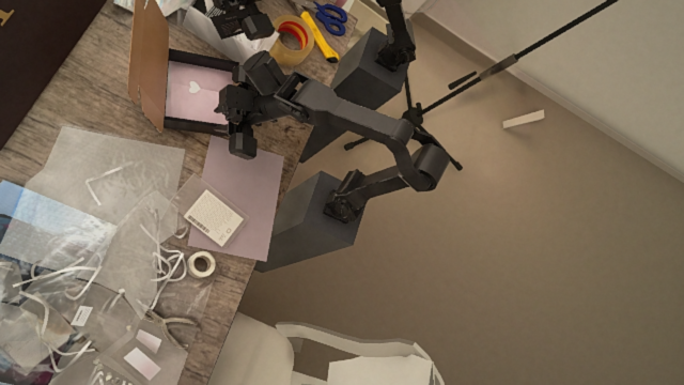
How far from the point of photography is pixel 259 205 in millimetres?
1195

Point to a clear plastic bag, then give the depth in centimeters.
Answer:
(199, 202), 113.0 centimeters

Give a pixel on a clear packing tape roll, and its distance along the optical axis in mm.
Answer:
(305, 41), 1315 mm

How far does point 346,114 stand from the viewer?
938 millimetres

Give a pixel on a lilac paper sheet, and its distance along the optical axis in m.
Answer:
[261,190], 1.205 m

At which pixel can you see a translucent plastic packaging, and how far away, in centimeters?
(57, 233), 96.8 centimeters

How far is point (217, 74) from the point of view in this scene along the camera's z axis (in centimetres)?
121.2

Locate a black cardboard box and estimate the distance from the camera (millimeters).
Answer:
(155,41), 1047 millimeters

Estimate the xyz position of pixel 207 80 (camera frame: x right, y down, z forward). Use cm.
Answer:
(-30.3, -25.2, 119.7)

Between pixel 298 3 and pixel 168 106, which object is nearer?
pixel 168 106

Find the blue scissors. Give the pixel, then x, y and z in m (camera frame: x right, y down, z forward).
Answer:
(325, 20), at (-0.043, -0.446, 1.377)

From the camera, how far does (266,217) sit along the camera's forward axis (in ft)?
3.924

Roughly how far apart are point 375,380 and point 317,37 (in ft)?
2.807

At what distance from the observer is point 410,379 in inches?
46.51

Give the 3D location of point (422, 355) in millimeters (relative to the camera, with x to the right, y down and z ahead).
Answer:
(176, 355, 1154)

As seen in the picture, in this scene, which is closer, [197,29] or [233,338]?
[197,29]

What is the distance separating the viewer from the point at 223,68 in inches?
47.81

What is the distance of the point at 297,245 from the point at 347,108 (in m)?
0.584

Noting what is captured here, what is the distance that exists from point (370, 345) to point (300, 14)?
0.834 meters

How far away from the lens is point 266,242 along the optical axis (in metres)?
1.183

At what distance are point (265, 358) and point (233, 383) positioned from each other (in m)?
0.101

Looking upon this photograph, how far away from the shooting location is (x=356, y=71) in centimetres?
143.2
